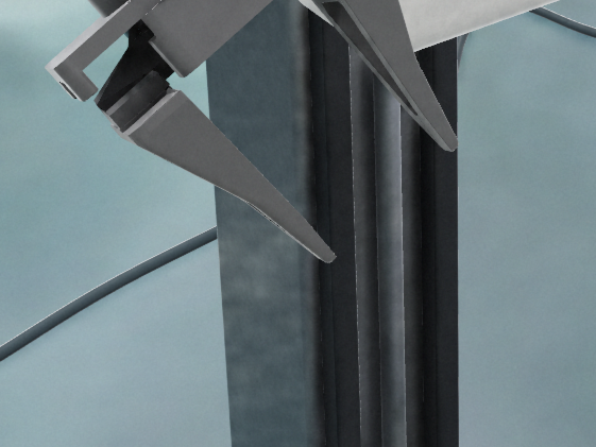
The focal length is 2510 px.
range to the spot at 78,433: 2.31 metres
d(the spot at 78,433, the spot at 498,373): 0.40 metres
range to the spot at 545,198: 2.60 metres
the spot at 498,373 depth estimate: 2.36 metres
